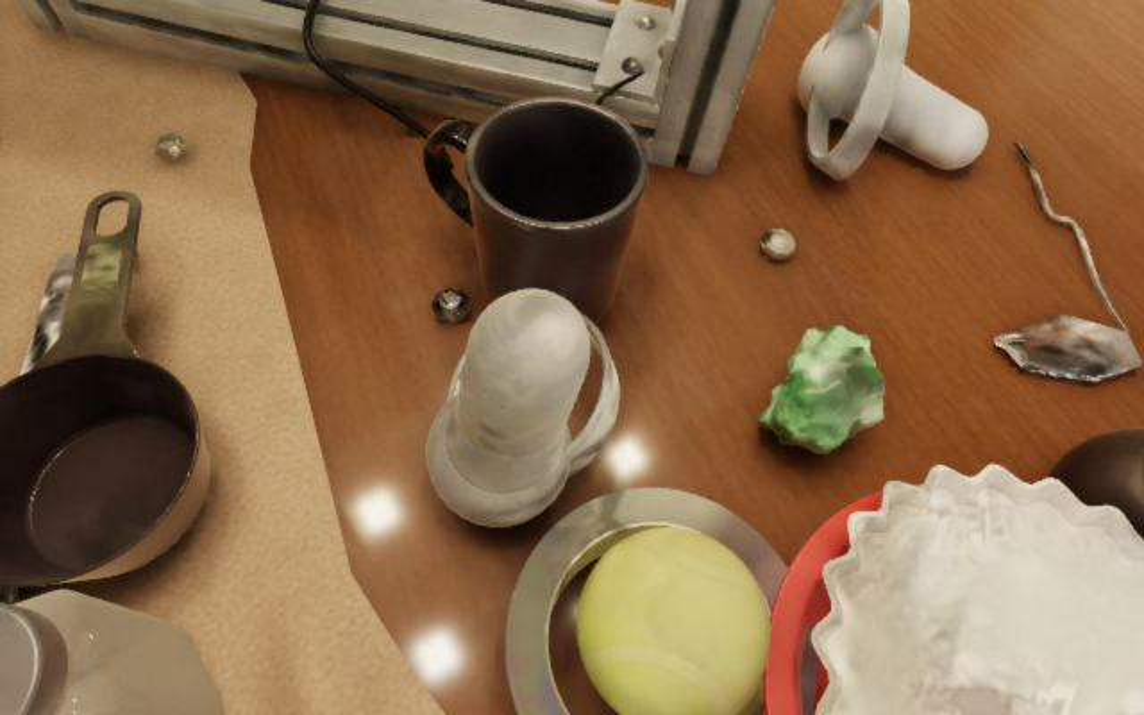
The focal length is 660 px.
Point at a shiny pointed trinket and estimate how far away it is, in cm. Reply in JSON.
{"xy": [1084, 356], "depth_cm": 32.7}
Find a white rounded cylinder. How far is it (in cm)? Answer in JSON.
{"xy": [497, 433], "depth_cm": 20.3}
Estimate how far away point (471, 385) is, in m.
0.194
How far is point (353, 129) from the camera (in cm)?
38.1
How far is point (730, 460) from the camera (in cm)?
29.7
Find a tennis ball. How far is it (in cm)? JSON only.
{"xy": [685, 658], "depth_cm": 19.6}
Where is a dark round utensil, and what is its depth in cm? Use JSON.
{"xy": [84, 438], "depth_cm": 27.8}
